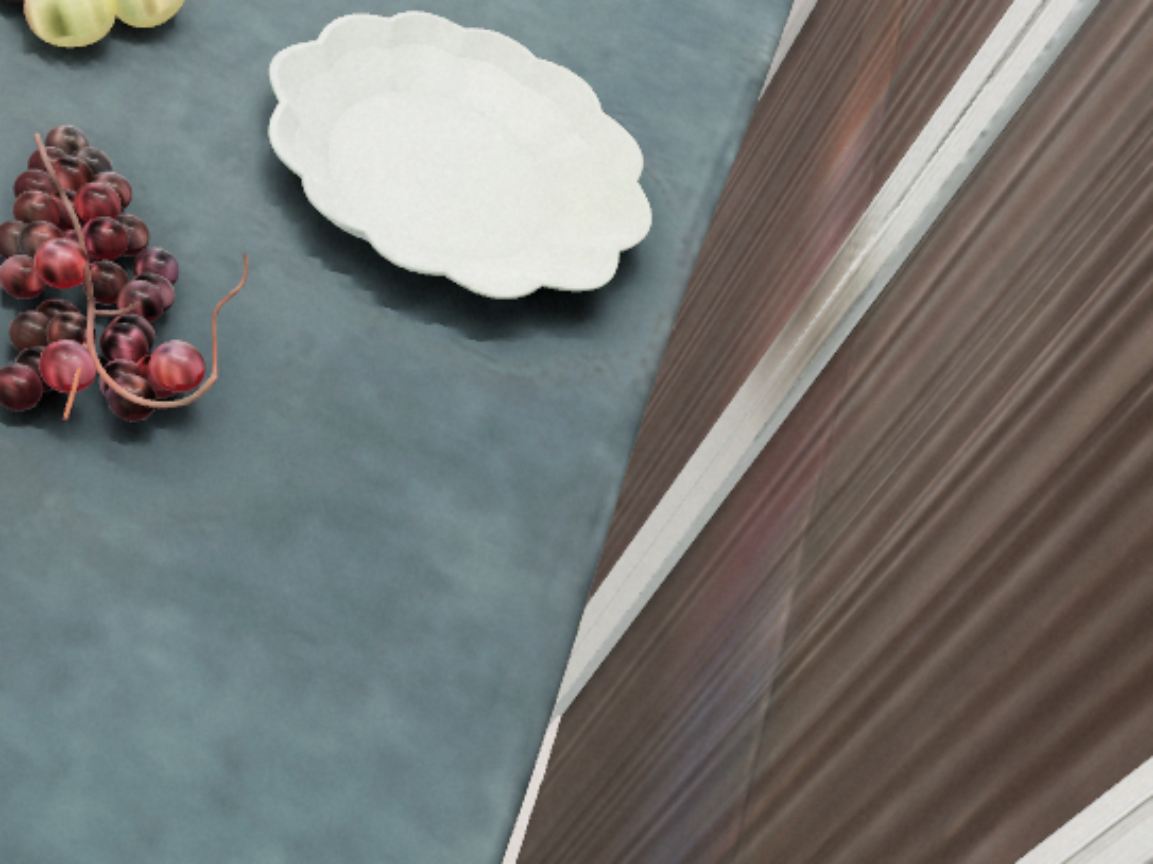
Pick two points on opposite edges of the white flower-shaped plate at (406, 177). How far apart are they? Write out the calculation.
True span ~ 17.1 cm
Edge pixels: (274, 91), (651, 217)
Span in the image = sqrt((651 - 274)**2 + (217 - 91)**2) = 397 px
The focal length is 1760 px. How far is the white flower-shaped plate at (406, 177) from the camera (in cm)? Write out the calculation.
Distance from the camera = focal length * true span / span in the image = 1760 * 17.1 / 397 = 75.8 cm
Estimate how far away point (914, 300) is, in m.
0.923
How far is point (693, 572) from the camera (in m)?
1.139
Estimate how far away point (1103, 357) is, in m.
0.621
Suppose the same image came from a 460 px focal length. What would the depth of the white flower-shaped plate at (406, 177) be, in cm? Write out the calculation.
Distance from the camera = focal length * true span / span in the image = 460 * 17.1 / 397 = 19.8 cm
